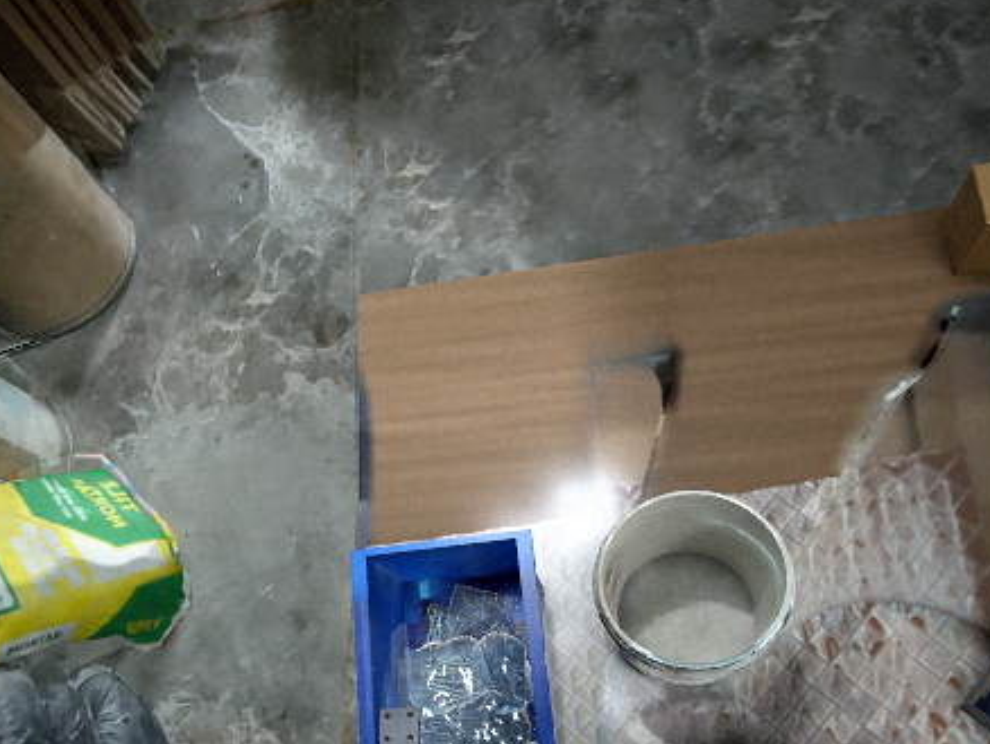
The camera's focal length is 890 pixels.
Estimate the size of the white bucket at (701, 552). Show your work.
Physical size ≈ 13.7 cm
Edges: (624, 516), (761, 654)
Apparent size = √((761 − 624)² + (654 − 516)²) = 194 px
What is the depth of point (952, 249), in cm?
86.7
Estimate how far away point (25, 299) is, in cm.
218.4
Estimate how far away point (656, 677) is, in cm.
79.5
